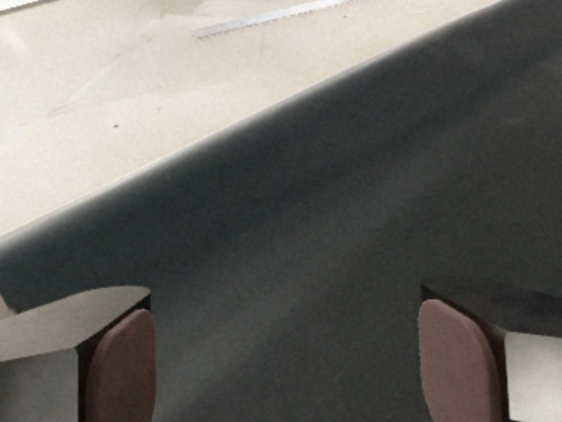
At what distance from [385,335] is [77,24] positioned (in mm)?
590

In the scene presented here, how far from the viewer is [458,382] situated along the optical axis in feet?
0.28

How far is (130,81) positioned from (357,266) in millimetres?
327

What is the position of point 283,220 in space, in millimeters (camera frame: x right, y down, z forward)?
(2, 5, 272)

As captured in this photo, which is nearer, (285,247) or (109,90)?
(285,247)

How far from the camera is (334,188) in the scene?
29.0 cm

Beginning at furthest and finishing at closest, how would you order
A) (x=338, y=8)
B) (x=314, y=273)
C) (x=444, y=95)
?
(x=338, y=8) > (x=444, y=95) > (x=314, y=273)

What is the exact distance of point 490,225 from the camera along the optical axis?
0.856ft

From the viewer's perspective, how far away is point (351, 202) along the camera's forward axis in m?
0.28

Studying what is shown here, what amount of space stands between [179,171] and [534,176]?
0.857 ft

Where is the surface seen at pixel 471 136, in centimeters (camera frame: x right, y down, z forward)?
(16.0, -6.4, 32.1)

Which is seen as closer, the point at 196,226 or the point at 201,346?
the point at 201,346

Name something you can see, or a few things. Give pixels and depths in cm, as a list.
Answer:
- long steel ruler [323,5]: 53.0 cm

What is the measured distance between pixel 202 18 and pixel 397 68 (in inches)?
12.48

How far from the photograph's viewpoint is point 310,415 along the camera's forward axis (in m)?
0.20

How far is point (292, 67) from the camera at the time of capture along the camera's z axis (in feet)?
1.37

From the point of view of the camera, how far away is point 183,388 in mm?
205

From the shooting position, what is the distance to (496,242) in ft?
0.83
